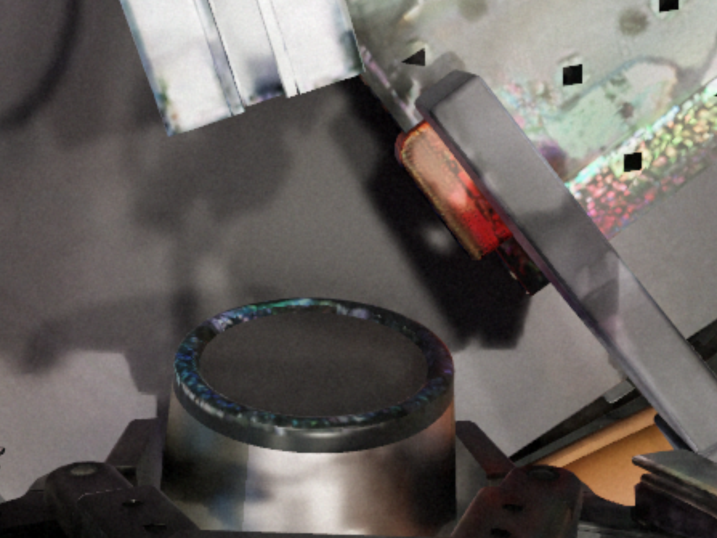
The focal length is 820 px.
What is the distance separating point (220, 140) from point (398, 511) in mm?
99

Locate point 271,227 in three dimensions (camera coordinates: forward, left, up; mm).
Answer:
(203, 22, 10)

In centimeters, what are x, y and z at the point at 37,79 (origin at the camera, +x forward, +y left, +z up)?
(18.7, 7.6, 4.5)

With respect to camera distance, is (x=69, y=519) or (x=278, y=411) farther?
(x=278, y=411)

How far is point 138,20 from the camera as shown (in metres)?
0.143

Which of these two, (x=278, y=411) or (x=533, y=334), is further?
(x=533, y=334)

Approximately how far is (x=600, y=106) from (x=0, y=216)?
0.478ft

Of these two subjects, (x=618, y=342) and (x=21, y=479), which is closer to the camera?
(x=618, y=342)

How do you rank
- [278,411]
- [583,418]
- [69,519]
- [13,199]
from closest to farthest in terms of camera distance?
[69,519] < [278,411] < [13,199] < [583,418]

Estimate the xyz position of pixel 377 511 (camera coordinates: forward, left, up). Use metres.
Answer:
(0.139, -0.003, -0.041)

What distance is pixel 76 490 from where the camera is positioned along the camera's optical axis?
119 mm

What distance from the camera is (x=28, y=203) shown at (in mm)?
195

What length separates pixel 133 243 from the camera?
20.1cm

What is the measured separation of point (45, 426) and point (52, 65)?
9.5cm

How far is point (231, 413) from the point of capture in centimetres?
13.5

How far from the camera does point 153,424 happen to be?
0.166 metres

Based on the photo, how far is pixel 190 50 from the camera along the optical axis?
0.146 meters

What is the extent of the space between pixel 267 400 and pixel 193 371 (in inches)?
0.59

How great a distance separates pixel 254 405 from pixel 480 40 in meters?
0.099

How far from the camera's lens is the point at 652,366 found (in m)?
0.176

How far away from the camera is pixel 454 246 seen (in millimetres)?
209

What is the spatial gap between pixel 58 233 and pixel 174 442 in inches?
3.00

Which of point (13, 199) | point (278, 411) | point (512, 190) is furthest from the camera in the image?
point (13, 199)
